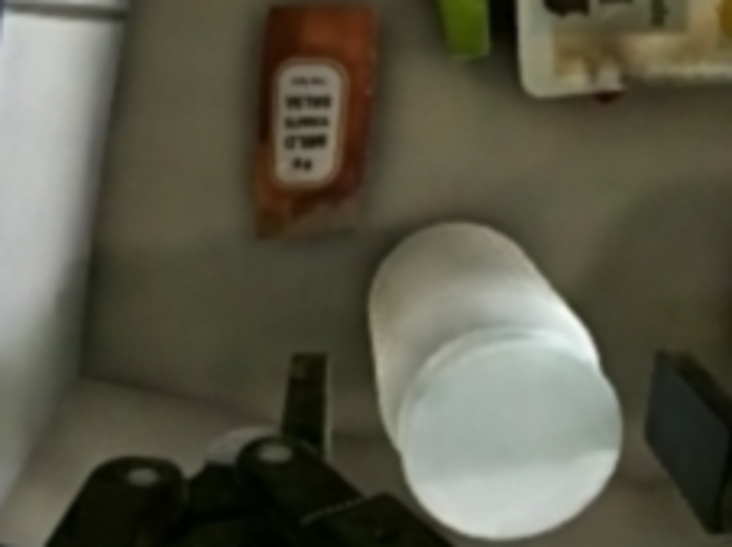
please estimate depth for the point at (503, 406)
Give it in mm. 164 mm.
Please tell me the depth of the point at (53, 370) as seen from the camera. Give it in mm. 226 mm.
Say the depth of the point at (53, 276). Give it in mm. 211 mm.
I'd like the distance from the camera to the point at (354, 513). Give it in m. 0.095 m.
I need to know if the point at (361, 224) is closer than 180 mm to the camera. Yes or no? No.
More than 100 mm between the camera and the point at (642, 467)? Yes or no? Yes.
